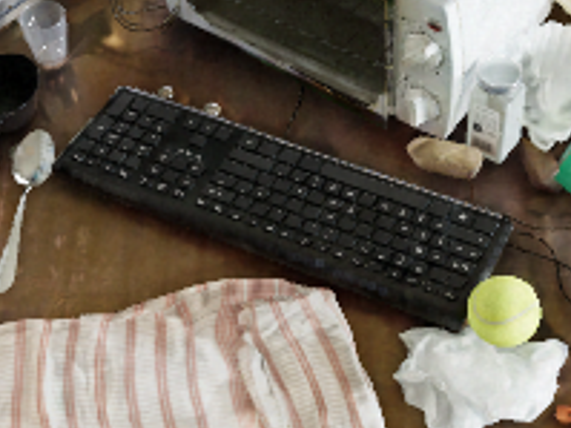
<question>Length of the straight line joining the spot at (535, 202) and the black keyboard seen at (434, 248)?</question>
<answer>0.13 metres</answer>
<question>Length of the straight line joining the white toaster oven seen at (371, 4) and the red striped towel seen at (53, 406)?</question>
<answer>0.48 metres</answer>
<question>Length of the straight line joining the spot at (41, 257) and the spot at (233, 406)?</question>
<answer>0.27 metres</answer>
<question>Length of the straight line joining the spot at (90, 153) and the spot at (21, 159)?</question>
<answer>0.08 metres</answer>
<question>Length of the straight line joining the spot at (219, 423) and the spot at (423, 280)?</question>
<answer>0.24 metres</answer>
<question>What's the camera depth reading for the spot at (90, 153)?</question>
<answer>1.47 metres</answer>
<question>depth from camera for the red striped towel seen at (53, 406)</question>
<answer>1.30 metres</answer>
